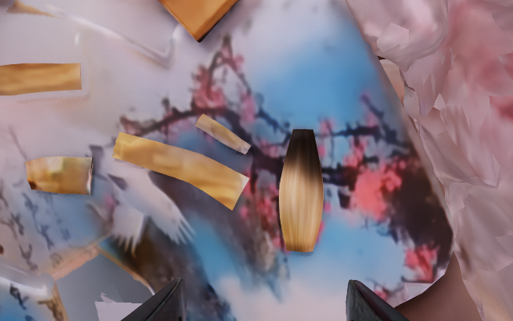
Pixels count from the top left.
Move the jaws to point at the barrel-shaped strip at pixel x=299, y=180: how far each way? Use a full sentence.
The gripper is lined up with the barrel-shaped strip at pixel x=299, y=180 once it moves 1.1 inches right and 0.2 inches up.
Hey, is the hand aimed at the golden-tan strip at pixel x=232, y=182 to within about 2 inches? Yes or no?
yes
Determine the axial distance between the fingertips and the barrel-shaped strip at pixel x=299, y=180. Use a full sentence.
Measured along the approach axis, the fingertips are short of the barrel-shaped strip at pixel x=299, y=180 by 4.0 inches.
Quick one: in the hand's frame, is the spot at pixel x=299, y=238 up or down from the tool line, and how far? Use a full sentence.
For the arm to point straight at the spot at pixel x=299, y=238, its up/down shift in the gripper frame is 1.5 inches down.
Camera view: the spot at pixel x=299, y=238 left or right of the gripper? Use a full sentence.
Measured against the claw, the spot at pixel x=299, y=238 lies right.
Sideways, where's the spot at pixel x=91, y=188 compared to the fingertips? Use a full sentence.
Compared with the fingertips, the spot at pixel x=91, y=188 sits off to the side by 5.3 inches left.
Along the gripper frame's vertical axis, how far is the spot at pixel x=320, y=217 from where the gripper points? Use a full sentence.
The gripper's vertical error to the spot at pixel x=320, y=217, expressed in its own frame, is 0.9 inches down.
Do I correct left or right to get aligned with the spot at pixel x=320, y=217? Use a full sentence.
Compared with the jaws, the spot at pixel x=320, y=217 is off to the right.
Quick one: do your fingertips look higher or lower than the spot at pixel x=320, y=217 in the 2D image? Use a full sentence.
The fingertips are lower in the 2D image.
